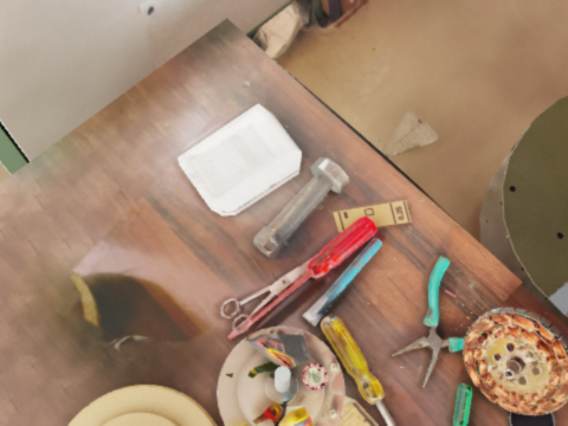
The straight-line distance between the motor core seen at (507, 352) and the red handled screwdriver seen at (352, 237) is 9.1 inches.
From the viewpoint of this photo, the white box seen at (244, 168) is 35.7 inches away.
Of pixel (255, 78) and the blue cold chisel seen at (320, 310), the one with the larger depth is pixel (255, 78).
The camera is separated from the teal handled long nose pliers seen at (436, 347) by 32.6 inches.
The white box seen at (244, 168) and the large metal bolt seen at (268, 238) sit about 4.4 inches from each other.
